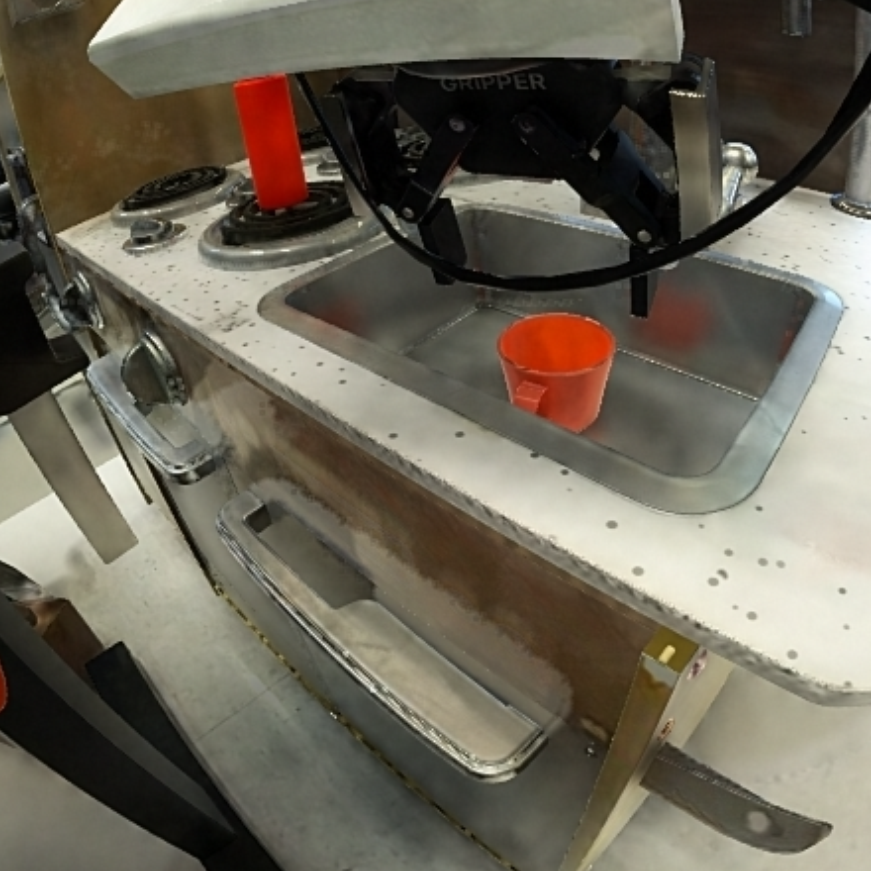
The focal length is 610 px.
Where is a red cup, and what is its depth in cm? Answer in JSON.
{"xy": [545, 385], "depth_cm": 27.3}
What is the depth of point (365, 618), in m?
0.29
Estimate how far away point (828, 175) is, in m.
0.36
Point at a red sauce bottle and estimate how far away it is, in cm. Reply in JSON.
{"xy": [270, 157], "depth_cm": 36.4}
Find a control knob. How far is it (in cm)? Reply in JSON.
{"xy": [151, 369], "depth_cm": 36.7}
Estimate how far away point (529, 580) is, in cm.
17.1
